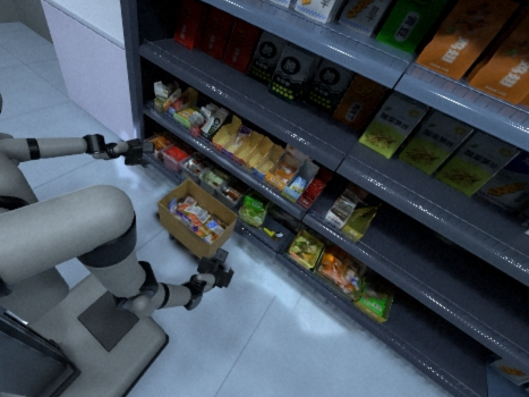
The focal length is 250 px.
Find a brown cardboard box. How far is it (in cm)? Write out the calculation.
Pixel: (176, 227)
Opposite edges: (168, 194), (225, 242)
Size in pixels = √((225 - 168)² + (242 - 194)²) = 75 px
True size ≈ 41.8 cm
Distance from the camera = focal length · true size / size in pixels = 250 · 41.8 / 75 = 139.3 cm
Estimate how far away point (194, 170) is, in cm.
168.9
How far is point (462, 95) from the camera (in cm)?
72.4
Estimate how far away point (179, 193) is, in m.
1.44
